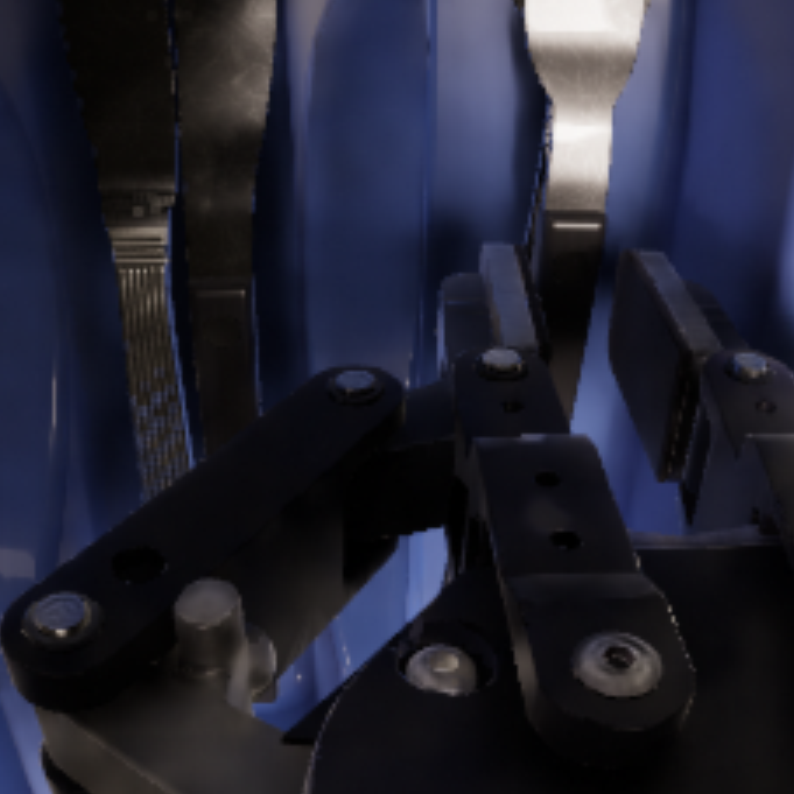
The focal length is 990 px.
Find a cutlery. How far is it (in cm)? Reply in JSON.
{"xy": [568, 260], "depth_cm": 17.0}
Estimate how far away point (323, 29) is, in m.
0.137
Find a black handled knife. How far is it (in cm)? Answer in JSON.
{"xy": [211, 12], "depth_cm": 16.1}
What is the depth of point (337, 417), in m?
0.112
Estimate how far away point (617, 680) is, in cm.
6.5
